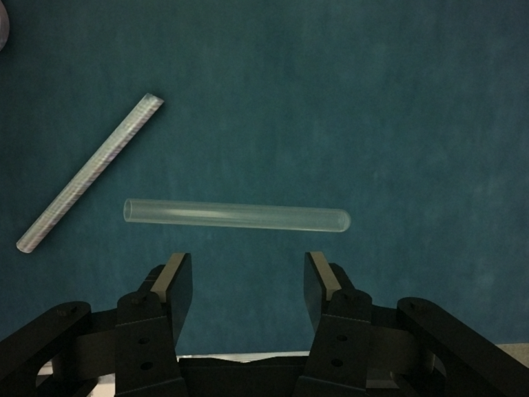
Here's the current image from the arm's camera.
the thin grey tube @ (116,141) vert. offset from the gripper's centerline, wrist cam: Up by 4 cm
the thin grey tube @ (116,141) L/R of the jaws: Left
Gripper-view vertical move to the spot at (412,146): Up
fingertips to the clear test tube @ (302,220) along approach axis: 17 cm
